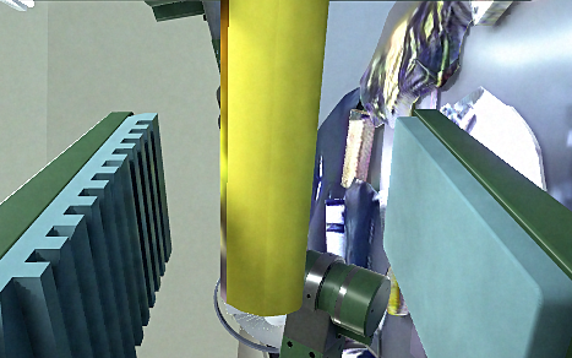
Quick one: depth of the elongated rectangular block located at <357, 155> in millimeters?
1011 mm
Give me the depth of the spot at <479, 99>. Give it in millimeters.
637 mm
How far away does the spot at <519, 86> sit from the point where this was shot in millimeters?
571 mm
